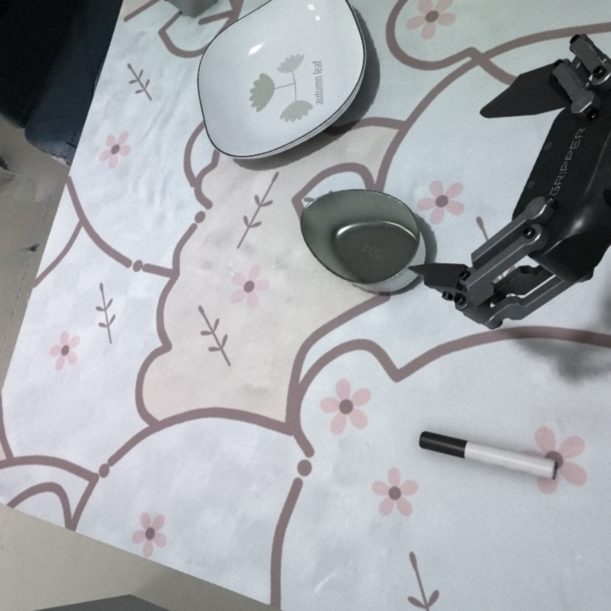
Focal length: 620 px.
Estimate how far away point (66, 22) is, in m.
1.417
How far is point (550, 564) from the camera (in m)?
0.434
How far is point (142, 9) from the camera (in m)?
0.815
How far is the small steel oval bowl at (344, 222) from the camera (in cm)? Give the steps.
Real span ≈ 11.9 cm
Edges: (302, 210), (424, 260)
Span in the image = sqrt((424 - 302)^2 + (260 - 210)^2) = 132 px
Distance = focal length * real span / span in the image = 620 * 11.9 / 132 = 55.9 cm
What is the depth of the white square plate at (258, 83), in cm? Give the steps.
Real span ≈ 18.6 cm
Edges: (202, 113), (362, 33)
Span in the image = sqrt((362 - 202)^2 + (113 - 33)^2) = 179 px
Distance = focal length * real span / span in the image = 620 * 18.6 / 179 = 64.4 cm
